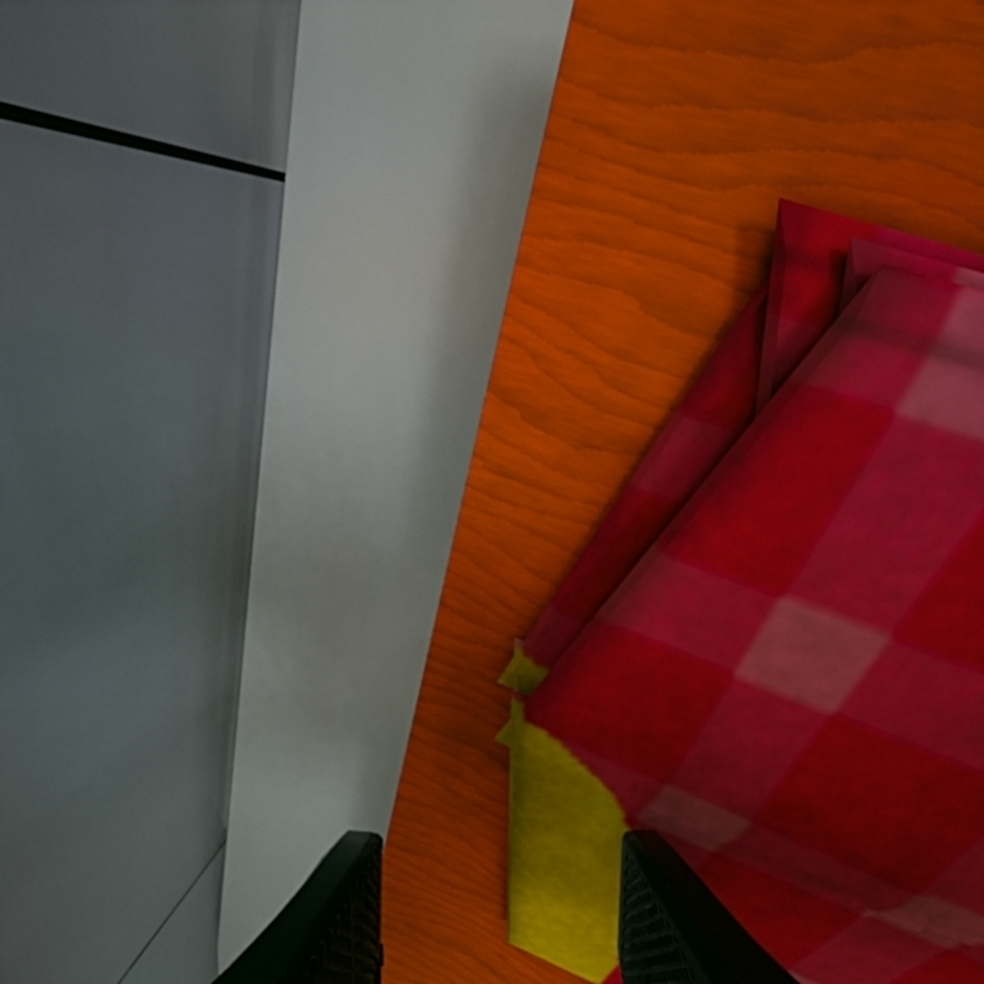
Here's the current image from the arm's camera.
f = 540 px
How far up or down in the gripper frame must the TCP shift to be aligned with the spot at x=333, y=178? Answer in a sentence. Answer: The end-effector-frame vertical offset from the gripper line to the spot at x=333, y=178 comes out to 16.7 centimetres up.
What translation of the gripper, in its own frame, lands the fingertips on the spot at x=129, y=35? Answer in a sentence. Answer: For the jaws to reach the spot at x=129, y=35, they need to travel 8.9 centimetres to the left, 17.7 centimetres up and 4.4 centimetres forward.
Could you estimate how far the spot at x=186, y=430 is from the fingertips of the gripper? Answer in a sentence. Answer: The Euclidean distance from the gripper fingertips to the spot at x=186, y=430 is 17.5 centimetres.
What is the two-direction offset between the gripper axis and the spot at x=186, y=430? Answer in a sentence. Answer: In the tool frame, pointing the fingers straight at the spot at x=186, y=430 calls for a shift of 11.0 centimetres to the left and 8.8 centimetres up.
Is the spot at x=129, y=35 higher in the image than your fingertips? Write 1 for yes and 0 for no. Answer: 1.
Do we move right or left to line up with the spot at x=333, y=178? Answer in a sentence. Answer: From the hand's current position, the spot at x=333, y=178 is to the left.
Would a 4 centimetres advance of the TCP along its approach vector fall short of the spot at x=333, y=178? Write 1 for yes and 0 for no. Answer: 1
